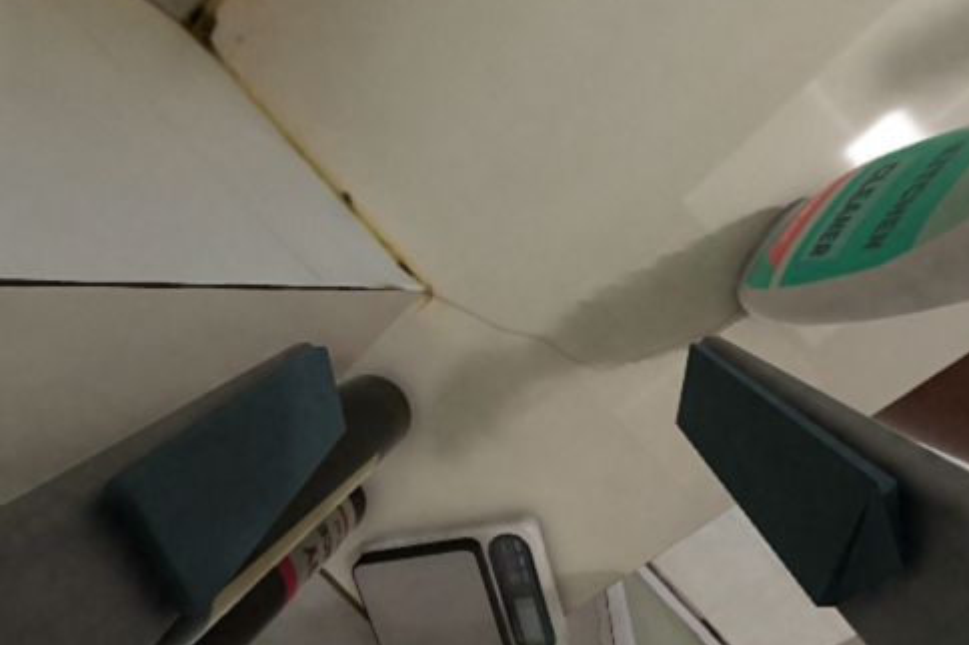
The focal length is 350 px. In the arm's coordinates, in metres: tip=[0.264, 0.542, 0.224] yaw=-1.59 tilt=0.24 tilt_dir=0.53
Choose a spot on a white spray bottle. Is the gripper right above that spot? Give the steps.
White spray bottle: at (933, 217)
Spot straight below the gripper: (546, 319)
Error right in the image ~ 0.143 m
Error up in the image ~ 0.045 m
Image right, in the arm's axes = (cos(yaw), sin(yaw)) = (cos(-1.59), sin(-1.59)) = (-0.019, -1.000)
Image up, in the arm's axes = (-sin(yaw), cos(yaw)) = (1.000, -0.019)
Move = error right * image right + error up * image up = 0.143 * (-0.019, -1.000) + 0.045 * (1.000, -0.019) = (0.042, -0.144) m
New position = tip + move = (0.264, 0.542) + (0.042, -0.144) = (0.306, 0.398) m
Distance to move = sqrt(0.042**2 + (-0.144)**2) = 0.150 m
Lined up (within 0.02 m)? 0.150 >= 0.02, so no
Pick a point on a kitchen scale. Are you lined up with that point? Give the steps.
Kitchen scale: at (503, 573)
Spot straight below the gripper: (546, 319)
Error right in the image ~ -0.035 m
Error up in the image ~ -0.215 m
Image right, in the arm's axes = (cos(yaw), sin(yaw)) = (cos(-1.59), sin(-1.59)) = (-0.019, -1.000)
Image up, in the arm's axes = (-sin(yaw), cos(yaw)) = (1.000, -0.019)
Move = error right * image right + error up * image up = -0.035 * (-0.019, -1.000) + (-0.215) * (1.000, -0.019) = (-0.214, 0.039) m
New position = tip + move = (0.264, 0.542) + (-0.214, 0.039) = (0.050, 0.581) m
Distance to move = sqrt((-0.214)**2 + 0.039**2) = 0.218 m
Lined up (within 0.02 m)? 0.218 >= 0.02, so no
